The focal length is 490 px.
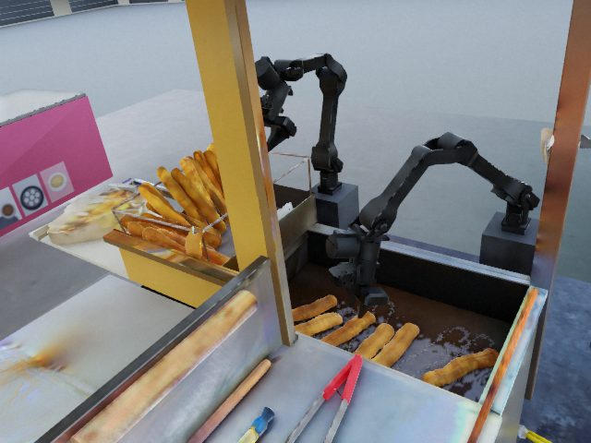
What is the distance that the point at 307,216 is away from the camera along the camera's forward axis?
4.900 ft

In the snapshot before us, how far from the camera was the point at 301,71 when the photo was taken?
1.326 m

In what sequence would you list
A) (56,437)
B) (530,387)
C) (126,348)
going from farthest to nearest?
(530,387) → (126,348) → (56,437)

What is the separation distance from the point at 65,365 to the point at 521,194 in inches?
46.52

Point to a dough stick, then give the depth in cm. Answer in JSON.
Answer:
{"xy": [453, 371], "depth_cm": 113.1}

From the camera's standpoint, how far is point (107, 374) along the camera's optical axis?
107.0 cm

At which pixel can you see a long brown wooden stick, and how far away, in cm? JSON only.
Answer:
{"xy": [491, 397], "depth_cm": 89.5}

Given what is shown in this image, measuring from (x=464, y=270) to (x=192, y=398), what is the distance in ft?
2.461

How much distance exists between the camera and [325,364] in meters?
1.023

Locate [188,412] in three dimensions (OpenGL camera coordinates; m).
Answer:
(-0.190, -0.340, -0.868)

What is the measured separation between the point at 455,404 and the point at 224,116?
674mm

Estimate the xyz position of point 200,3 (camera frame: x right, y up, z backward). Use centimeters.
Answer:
(-15.0, 34.5, -76.9)

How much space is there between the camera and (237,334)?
940 millimetres

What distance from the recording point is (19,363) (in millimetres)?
1137

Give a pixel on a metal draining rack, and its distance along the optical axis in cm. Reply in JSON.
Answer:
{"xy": [305, 214], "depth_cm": 147.8}

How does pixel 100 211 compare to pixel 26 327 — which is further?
pixel 100 211

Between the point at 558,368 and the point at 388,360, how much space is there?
1.298 meters

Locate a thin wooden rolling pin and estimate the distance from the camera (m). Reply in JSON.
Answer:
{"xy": [247, 382], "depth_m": 0.978}

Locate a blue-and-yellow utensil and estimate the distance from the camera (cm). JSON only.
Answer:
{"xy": [252, 431], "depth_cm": 87.1}

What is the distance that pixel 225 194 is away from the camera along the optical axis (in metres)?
0.955

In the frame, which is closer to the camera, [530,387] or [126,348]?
[126,348]

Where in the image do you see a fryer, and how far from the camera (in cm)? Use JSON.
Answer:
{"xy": [475, 294], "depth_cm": 127.4}

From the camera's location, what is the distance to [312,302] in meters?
1.421
